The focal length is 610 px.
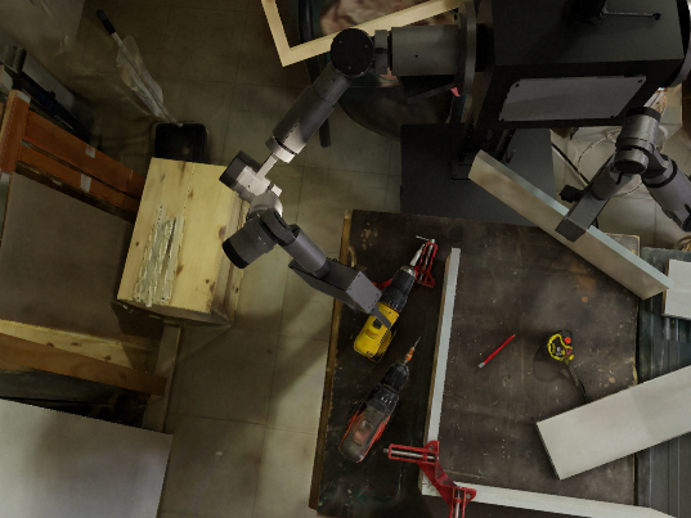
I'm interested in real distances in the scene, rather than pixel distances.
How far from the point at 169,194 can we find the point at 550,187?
4.185ft

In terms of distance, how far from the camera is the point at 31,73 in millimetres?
2191

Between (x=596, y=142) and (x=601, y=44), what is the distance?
1.53 meters

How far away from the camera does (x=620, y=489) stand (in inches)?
49.49

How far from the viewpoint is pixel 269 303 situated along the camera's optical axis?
2.30 m

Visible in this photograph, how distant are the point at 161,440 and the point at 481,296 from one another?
134.3 centimetres

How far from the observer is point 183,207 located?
2.06m

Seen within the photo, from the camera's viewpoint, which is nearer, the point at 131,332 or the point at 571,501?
the point at 571,501

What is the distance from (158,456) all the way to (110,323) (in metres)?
0.51

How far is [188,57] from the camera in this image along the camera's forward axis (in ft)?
8.43

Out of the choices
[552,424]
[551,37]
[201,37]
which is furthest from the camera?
[201,37]

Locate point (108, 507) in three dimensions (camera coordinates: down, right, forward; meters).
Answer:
(0.765, -0.730, 1.856)

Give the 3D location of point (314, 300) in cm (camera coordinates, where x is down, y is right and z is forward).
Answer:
(15.6, -11.7, 229.1)

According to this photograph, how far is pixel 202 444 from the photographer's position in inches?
86.12

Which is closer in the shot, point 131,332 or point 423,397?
point 423,397

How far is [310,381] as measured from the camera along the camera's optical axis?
2220 millimetres

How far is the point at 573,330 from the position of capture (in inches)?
52.72
